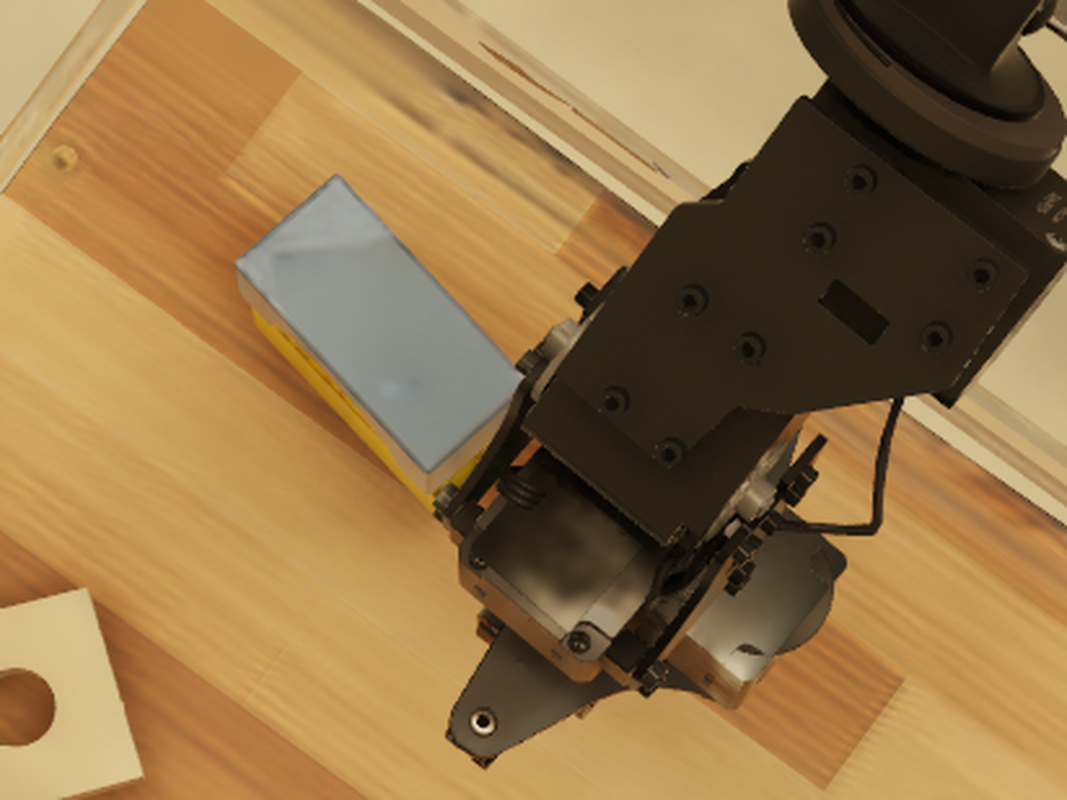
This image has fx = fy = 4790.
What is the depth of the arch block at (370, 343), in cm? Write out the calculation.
Real size ≈ 3.0 cm
Edge pixels: (331, 379), (438, 282)
Size in the image = √((438 − 331)² + (379 − 282)²) = 144 px
Depth = focal length × real size / size in the image = 4790 × 3.0 / 144 = 99.8 cm
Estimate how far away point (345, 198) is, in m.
0.991
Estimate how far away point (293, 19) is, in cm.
105.6
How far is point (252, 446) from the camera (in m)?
1.044
